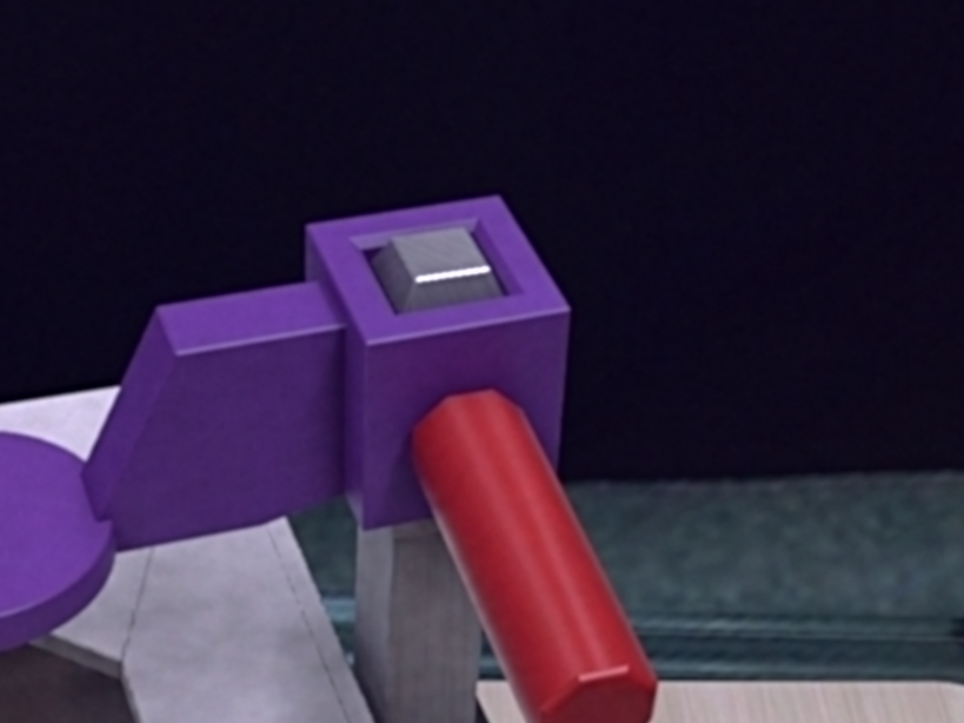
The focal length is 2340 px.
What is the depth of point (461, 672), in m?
0.326
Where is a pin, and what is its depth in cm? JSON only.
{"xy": [477, 464], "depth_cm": 27.5}
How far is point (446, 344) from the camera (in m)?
0.281
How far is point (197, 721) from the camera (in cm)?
31.6
